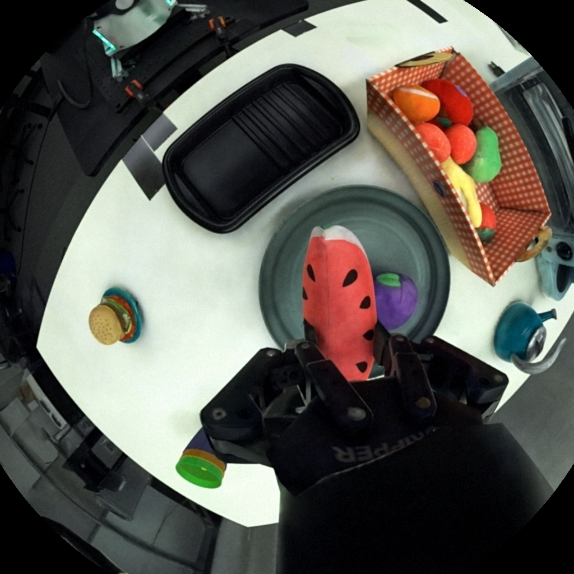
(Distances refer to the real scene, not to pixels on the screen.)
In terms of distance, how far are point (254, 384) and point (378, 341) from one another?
0.085 metres

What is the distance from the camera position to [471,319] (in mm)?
303

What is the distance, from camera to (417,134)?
0.163 metres

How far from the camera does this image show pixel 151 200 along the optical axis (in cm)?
28.4

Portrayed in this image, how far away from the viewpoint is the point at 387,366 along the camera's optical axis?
12.2 centimetres

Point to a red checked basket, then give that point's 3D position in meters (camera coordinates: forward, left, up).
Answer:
(510,186), at (0.205, -0.331, 0.149)

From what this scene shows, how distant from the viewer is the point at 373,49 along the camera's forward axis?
8.34 inches

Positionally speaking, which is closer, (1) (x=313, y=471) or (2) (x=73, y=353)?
(1) (x=313, y=471)

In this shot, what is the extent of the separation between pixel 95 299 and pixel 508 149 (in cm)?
70.4

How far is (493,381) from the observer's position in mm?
68

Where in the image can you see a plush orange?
(417,110)

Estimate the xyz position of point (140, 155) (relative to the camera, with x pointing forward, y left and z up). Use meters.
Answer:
(0.267, 0.224, 0.202)

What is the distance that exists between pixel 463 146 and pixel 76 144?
70.7cm

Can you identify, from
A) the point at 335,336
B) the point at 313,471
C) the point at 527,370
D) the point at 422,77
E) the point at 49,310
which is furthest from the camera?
the point at 49,310

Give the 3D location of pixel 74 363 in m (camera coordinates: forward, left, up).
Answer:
(0.366, 0.504, -0.182)

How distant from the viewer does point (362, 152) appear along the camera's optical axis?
0.259 meters

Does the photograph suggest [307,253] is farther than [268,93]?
No

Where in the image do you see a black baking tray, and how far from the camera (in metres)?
(272, 144), 0.261 metres

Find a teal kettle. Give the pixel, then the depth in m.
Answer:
[505,346], 0.273 m

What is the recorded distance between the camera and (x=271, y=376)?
0.114 metres

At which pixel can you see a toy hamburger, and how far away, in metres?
[121, 324], 0.282 metres

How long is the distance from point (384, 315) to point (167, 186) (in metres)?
0.304
